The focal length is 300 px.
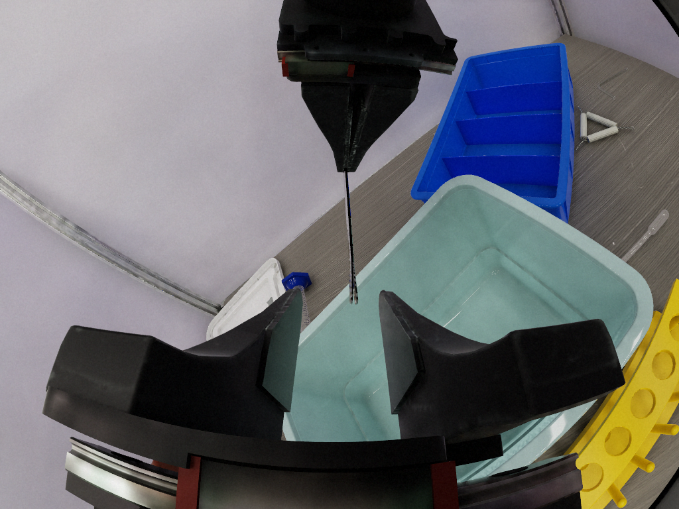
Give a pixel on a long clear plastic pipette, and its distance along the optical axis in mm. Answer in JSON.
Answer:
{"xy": [659, 221], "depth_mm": 196}

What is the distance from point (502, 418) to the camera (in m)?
0.035

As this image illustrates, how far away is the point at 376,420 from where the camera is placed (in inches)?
13.00

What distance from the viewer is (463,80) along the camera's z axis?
428mm

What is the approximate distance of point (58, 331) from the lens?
0.407 meters

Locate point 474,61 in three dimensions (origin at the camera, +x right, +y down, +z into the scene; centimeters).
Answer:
(25.2, -36.0, 44.0)

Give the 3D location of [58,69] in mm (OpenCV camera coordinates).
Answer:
(-530, -350, 305)

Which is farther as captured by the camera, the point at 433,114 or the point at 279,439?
the point at 433,114

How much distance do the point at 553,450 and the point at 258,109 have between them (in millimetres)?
656

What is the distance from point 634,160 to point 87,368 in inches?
19.84

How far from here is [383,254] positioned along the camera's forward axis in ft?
0.892

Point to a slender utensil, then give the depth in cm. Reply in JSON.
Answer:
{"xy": [351, 265], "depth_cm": 15.5}

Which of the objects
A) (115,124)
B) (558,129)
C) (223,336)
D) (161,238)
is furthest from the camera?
(161,238)

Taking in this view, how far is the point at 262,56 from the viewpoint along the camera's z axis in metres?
0.428

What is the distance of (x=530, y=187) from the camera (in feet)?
1.129

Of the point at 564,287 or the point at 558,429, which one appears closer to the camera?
the point at 558,429

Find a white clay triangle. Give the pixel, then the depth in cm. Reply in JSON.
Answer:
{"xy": [583, 133], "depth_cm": 30.7}

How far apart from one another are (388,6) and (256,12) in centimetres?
43.4

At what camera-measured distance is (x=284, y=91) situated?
0.483 metres

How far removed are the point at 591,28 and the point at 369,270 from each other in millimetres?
734
